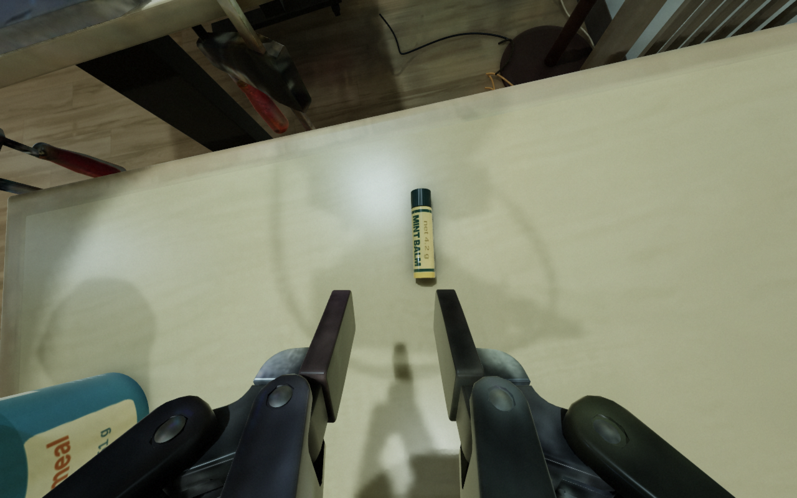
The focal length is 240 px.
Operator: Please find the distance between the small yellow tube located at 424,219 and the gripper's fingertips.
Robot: around 9.3 cm
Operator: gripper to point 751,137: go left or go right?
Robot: right
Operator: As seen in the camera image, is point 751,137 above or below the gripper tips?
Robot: above
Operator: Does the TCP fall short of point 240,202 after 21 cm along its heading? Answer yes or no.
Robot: no
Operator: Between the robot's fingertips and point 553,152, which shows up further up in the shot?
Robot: point 553,152
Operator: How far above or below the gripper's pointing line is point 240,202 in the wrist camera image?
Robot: up: 1.3 cm
